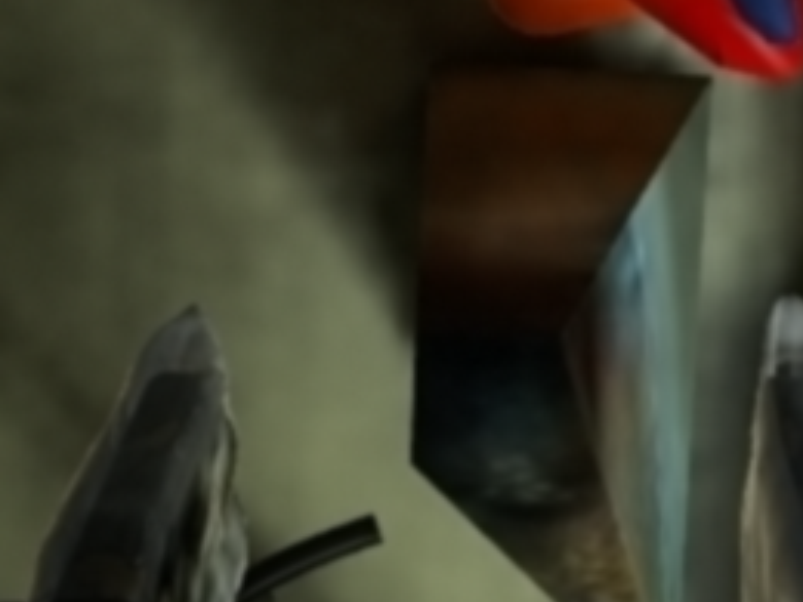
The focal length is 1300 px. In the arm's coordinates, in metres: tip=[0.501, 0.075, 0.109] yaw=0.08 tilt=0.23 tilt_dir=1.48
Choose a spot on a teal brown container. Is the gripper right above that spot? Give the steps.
Teal brown container: at (582, 341)
Spot straight below the gripper: (472, 94)
Offset right in the picture ≈ 0.011 m
Offset up in the picture ≈ 0.001 m
Picture right, in the arm's axes = (cos(yaw), sin(yaw)) = (cos(0.08), sin(0.08)) = (0.997, 0.080)
Picture up, in the arm's axes = (-sin(yaw), cos(yaw)) = (-0.080, 0.997)
Move = offset right · picture right + offset up · picture up = 0.011 · (0.997, 0.080) + 0.001 · (-0.080, 0.997) = (0.011, 0.002) m
Goal = tip + move = (0.501, 0.075) + (0.011, 0.002) = (0.512, 0.077) m
Distance to move = √(0.011² + 0.002²) = 0.011 m
Lined up (within 0.02 m)? 0.011 < 0.02, so yes
